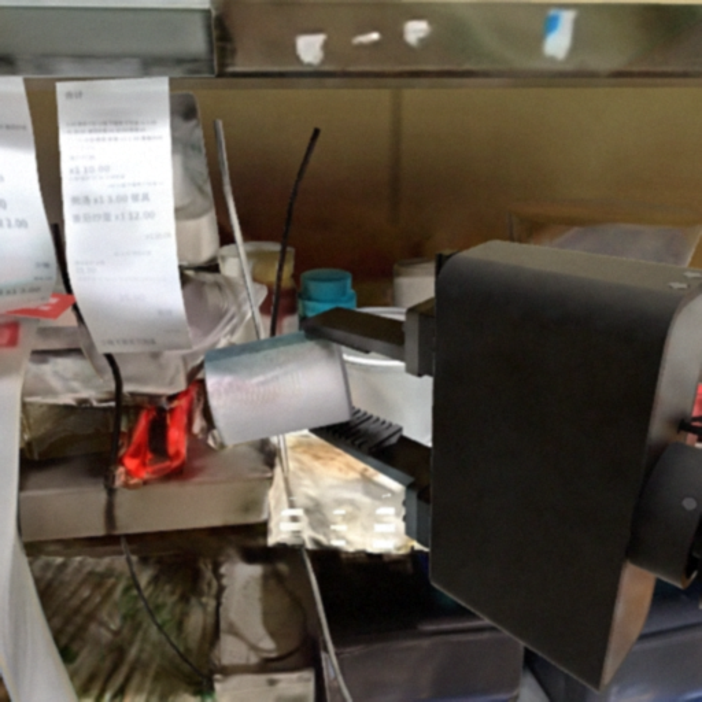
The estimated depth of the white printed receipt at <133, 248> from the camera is 0.322 metres.
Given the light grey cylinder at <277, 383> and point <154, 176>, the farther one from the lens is point <154, 176>.
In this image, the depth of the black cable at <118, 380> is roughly 0.380 metres.
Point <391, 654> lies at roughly 0.530 metres from the camera.
